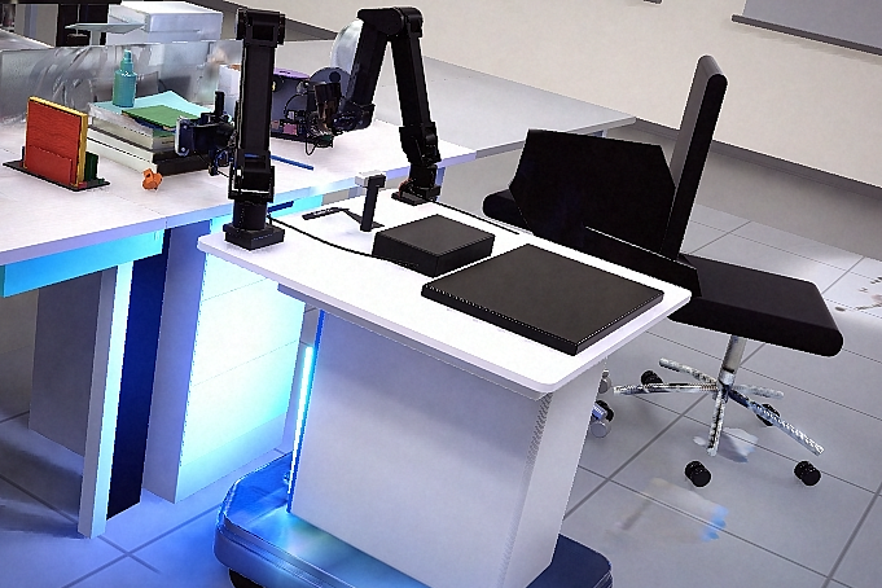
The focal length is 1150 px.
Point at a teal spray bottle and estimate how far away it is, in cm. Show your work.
Pixel: (123, 86)
Opposite edges: (122, 107), (127, 50)
Size in the image = sqrt((127 - 122)^2 + (107 - 50)^2) = 57 px
True size: about 11.9 cm
Distance from the camera = focal length * true size / size in the image = 1150 * 11.9 / 57 = 240.1 cm
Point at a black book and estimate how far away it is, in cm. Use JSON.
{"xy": [110, 139], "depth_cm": 240.2}
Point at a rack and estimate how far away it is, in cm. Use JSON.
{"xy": [38, 159], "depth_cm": 221.3}
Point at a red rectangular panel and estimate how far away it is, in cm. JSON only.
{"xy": [65, 134], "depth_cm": 217.2}
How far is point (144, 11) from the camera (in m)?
2.93
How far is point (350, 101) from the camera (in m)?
2.59
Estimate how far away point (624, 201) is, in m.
3.00
